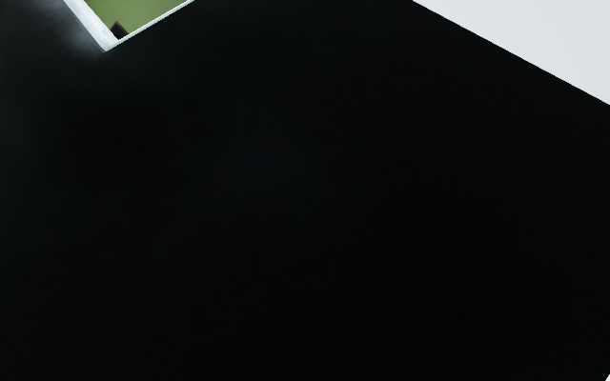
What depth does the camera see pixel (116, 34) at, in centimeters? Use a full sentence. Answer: The estimated depth of pixel (116, 34) from the camera is 107.2 centimeters.
